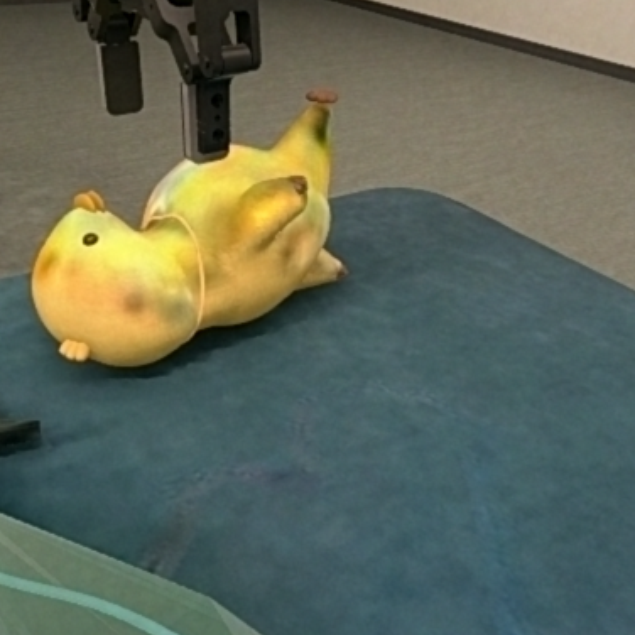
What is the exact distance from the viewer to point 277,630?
293 millimetres

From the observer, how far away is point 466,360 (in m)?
0.471

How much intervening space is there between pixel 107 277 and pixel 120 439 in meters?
0.085

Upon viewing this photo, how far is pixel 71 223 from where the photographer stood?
40.2cm

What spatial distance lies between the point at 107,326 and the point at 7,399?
7.3 cm

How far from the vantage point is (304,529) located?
0.340 metres

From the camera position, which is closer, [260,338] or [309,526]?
[309,526]

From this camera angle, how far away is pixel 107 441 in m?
0.379

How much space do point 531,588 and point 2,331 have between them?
0.340 m

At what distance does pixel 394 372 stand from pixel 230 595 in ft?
0.621

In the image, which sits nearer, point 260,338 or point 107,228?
point 107,228

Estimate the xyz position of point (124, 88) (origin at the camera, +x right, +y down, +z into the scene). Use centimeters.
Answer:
(-10.8, -12.7, 41.1)

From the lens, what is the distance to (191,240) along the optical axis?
0.416 meters

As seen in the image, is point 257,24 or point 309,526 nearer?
point 257,24

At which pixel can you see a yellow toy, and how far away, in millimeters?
(83, 279), 384 millimeters

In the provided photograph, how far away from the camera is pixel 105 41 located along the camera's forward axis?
1.301 feet

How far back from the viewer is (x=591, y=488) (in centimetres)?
37.9

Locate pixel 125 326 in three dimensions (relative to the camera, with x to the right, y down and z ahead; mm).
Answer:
(-103, 5, 390)
